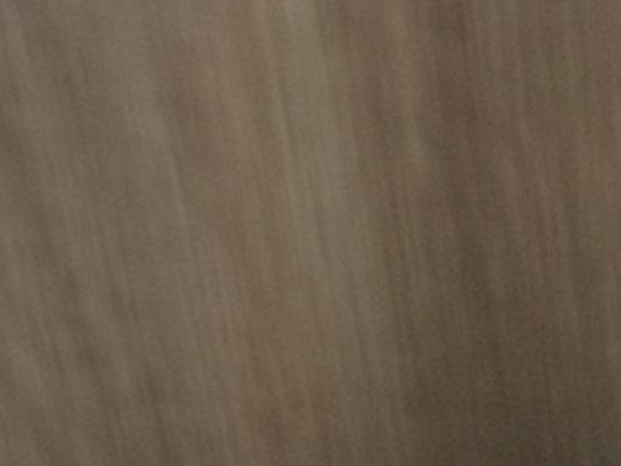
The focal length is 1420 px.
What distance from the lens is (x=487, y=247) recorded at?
0.708 feet

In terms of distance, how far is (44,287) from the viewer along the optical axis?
0.685ft

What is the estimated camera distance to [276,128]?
205 mm

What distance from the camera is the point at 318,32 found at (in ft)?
0.659

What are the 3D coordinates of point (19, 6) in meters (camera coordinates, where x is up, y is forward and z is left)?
(0.031, 0.194, 0.040)

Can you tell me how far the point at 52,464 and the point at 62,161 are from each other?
0.158 ft

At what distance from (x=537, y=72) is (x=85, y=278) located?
73mm

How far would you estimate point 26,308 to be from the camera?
210mm

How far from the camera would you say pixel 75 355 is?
8.39 inches

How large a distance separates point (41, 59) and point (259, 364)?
57 mm

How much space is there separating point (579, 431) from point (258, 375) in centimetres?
5.3

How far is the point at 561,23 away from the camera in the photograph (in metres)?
0.205

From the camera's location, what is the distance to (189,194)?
0.207 metres

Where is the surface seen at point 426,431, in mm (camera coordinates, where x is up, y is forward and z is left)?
(-31, 225, -18)

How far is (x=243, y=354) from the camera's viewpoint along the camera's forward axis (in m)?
0.217

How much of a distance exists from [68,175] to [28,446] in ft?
0.142

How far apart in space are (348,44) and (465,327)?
0.160 feet

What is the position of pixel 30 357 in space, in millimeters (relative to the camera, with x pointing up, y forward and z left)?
(-18, 212, 41)
